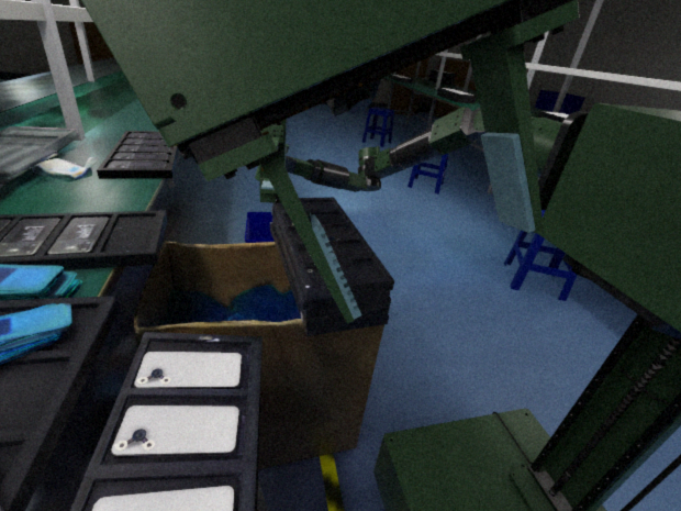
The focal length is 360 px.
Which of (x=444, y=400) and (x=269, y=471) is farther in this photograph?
(x=444, y=400)

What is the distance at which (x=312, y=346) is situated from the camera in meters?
0.922

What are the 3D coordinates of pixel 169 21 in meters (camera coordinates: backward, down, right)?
(-0.099, -0.065, -0.048)

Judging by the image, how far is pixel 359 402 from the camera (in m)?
1.110

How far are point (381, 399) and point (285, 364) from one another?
26.08 inches

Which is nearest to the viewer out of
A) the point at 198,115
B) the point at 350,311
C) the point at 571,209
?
the point at 198,115

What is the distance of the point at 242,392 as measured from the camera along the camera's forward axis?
584 mm

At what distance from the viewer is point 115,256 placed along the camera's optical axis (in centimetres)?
70.4

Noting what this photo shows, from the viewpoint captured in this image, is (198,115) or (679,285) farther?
(679,285)

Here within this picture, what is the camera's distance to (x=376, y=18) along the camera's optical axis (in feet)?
0.360

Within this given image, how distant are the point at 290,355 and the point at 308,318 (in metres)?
0.174

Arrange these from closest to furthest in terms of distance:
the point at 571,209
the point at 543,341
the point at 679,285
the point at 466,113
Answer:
the point at 679,285, the point at 571,209, the point at 466,113, the point at 543,341

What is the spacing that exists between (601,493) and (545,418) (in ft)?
2.450

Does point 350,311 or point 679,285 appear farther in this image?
point 679,285

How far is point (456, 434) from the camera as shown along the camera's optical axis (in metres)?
1.060

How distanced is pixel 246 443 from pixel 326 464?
2.630ft

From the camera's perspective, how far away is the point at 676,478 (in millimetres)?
1284

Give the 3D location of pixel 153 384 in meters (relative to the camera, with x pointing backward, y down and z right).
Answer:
(-0.564, 0.204, -0.298)

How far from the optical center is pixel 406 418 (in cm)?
137.2

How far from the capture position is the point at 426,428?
1.067m

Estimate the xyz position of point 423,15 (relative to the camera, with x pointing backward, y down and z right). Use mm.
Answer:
(-112, -76, 26)

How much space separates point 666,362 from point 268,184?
78.6cm

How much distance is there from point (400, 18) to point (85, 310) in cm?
65.9
